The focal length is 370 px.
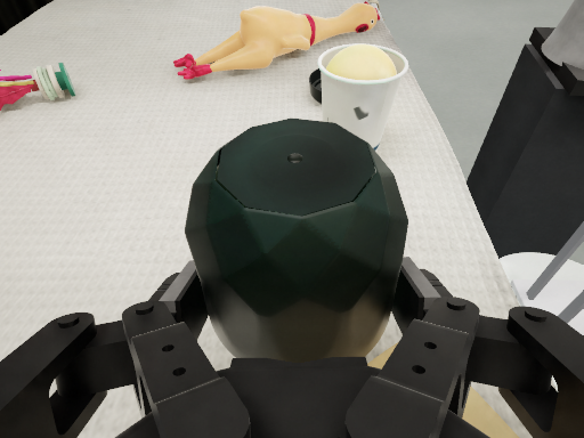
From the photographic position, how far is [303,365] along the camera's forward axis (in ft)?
0.271

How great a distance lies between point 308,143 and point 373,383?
0.071 m

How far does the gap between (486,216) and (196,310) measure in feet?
1.984

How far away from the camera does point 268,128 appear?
11.8 cm

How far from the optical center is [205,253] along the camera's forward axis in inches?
4.06

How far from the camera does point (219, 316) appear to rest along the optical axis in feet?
0.390

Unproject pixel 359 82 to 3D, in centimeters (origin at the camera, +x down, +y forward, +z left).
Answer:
(-10.2, 27.5, -5.1)

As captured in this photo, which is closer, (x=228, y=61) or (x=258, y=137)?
(x=258, y=137)

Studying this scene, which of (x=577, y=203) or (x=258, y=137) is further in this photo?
(x=577, y=203)

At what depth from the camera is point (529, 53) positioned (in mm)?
522

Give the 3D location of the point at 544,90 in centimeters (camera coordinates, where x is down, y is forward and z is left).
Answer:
(-16.5, 47.2, -32.4)

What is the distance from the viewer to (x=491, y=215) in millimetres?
603

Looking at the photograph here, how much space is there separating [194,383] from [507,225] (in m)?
0.663

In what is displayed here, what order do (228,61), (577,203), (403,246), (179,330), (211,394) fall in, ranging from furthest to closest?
(577,203) > (228,61) > (403,246) > (179,330) > (211,394)

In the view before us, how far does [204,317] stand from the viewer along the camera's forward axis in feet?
0.461

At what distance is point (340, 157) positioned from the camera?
0.106m
